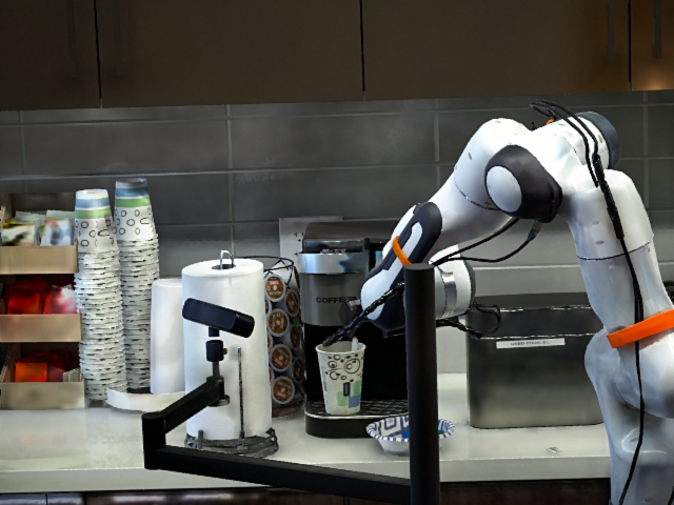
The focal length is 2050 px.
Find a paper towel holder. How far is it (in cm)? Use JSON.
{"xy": [196, 442], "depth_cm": 349.1}
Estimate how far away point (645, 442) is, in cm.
291.8
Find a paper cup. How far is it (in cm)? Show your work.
Pixel: (339, 361)
Opposite edges: (321, 377), (362, 377)
Size in pixels = 362 − 321 = 41 px
Physical size ≈ 7.1 cm
Depth = focal length × physical size / size in pixels = 2050 × 7.1 / 41 = 355.0 cm
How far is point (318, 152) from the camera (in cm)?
398.0
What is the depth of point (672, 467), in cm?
290.5
